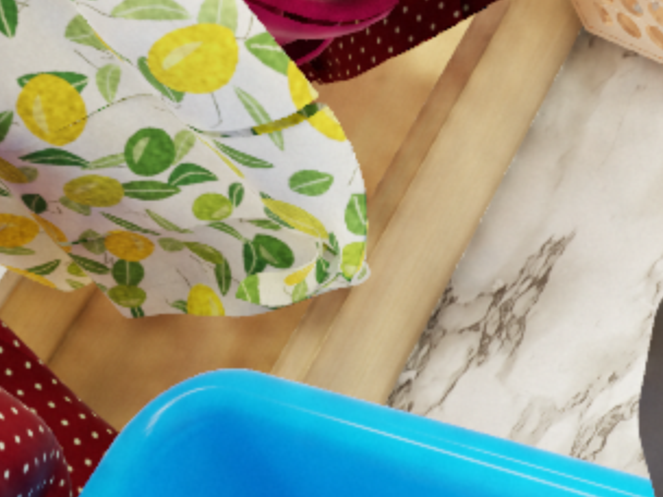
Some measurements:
Operator: distance camera the spot at pixel (430,478)
A rough figure will do.
Robot: Around 30 centimetres
Operator: How far away does the spot at pixel (661,271) sit from the point where this was shot? A rough figure will do.
Robot: Around 46 centimetres
Operator: Which sits in front relative to the camera, the spot at pixel (367,371) or the spot at pixel (217,434)?
Robot: The spot at pixel (217,434)
Operator: Along the viewing direction, how far away is the spot at pixel (125,378)? A rough figure will do.
Robot: Around 58 centimetres
Operator: Estimate depth: the spot at pixel (502,160). A rough figure will do.
Robot: Around 53 centimetres
